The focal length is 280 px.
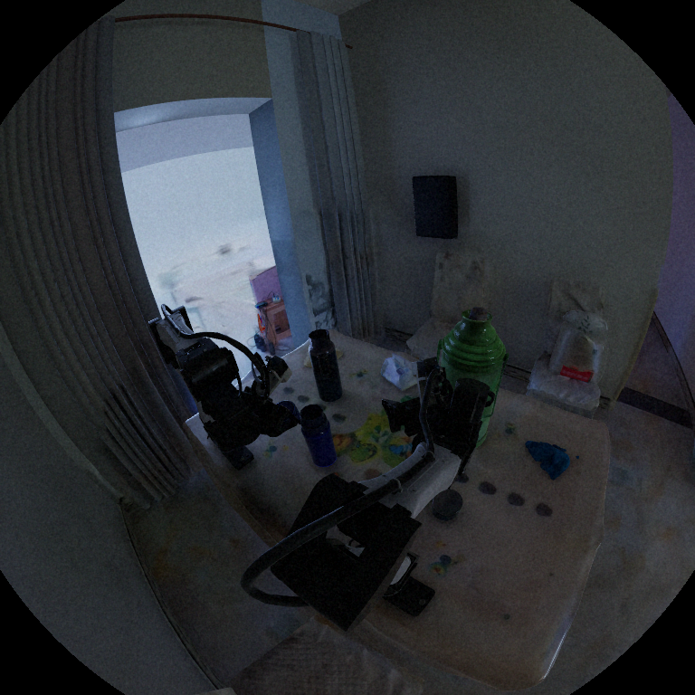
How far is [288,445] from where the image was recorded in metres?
0.81

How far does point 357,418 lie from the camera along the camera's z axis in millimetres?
878

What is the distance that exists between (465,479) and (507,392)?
389mm

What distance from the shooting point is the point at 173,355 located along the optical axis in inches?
22.34

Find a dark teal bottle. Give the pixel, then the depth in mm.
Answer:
(318, 347), 857 mm

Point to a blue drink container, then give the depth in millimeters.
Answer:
[314,437], 662 millimeters

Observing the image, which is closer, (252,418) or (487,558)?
(252,418)

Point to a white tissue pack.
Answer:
[396,371]

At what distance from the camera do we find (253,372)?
1.604ft

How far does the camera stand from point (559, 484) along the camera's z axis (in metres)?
0.54

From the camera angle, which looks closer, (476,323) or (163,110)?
(476,323)

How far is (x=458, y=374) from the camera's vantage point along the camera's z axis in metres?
0.60

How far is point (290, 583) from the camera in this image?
18.2 centimetres

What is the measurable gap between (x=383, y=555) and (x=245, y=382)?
41.17 inches

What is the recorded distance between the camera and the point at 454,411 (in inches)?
15.72

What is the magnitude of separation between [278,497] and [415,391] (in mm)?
562

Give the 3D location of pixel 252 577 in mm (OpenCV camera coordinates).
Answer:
(-63, 153, 137)

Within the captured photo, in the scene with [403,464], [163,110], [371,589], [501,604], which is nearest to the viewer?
[371,589]

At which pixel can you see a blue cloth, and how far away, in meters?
[556,459], 0.580 meters

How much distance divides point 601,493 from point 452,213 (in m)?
1.78

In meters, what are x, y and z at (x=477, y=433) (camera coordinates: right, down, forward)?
(0.215, 0.143, 0.421)
